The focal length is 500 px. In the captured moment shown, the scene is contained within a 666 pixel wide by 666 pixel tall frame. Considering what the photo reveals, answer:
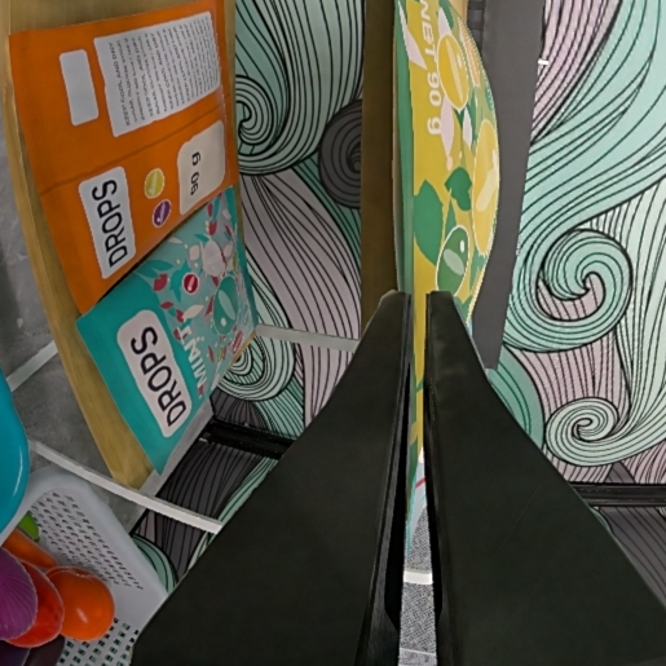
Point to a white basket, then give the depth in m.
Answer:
[58,481], 0.305 m

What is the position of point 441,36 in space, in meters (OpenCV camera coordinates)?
(0.022, -0.064, 0.092)

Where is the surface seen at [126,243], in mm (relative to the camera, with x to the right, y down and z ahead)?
(-106, -40, 235)

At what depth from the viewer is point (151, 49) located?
0.674 ft

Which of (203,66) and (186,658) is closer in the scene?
(186,658)

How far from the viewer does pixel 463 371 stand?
0.066 meters

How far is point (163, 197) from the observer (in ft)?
0.805

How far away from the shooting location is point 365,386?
6.6cm

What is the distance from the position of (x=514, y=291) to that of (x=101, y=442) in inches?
17.03

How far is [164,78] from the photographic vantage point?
21.8 cm

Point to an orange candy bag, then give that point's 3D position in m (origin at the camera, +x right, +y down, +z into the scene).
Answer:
(80, 93), at (-0.114, -0.094, 0.179)

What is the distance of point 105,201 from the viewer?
0.695 ft

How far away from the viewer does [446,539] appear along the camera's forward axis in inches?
1.69

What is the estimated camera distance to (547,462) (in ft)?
0.160

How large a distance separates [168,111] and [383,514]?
0.774 ft

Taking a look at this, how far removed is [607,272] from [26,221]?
51.4 cm

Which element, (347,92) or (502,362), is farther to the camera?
(502,362)

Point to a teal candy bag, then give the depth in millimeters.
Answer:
(148,326), 264 millimeters

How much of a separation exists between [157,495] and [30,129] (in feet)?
1.872
